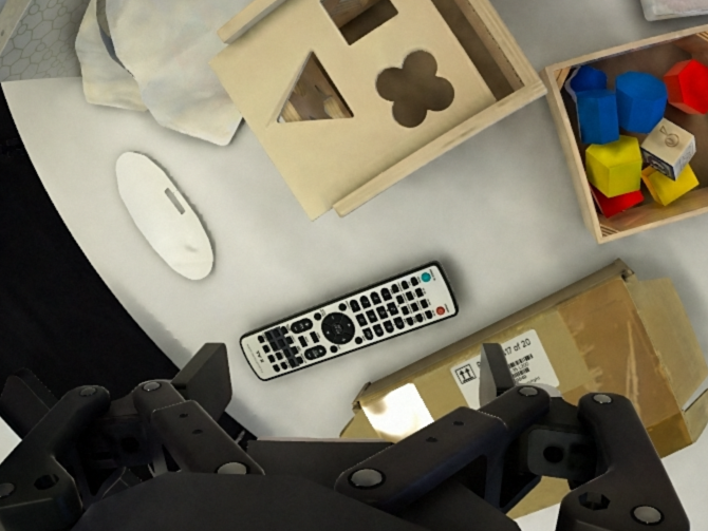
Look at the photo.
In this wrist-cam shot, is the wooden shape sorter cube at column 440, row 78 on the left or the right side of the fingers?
Right

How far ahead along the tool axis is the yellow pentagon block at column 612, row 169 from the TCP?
18.0 centimetres

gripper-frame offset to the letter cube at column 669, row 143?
Right: 20.0 centimetres, up: 8.6 centimetres and forward: 18.6 centimetres

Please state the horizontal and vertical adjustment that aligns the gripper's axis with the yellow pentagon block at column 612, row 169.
Right: 15.4 centimetres and up: 6.4 centimetres

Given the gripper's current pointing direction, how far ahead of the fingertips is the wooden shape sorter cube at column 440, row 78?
25.7 centimetres

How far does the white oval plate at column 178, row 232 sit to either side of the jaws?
Left: 20.4 centimetres

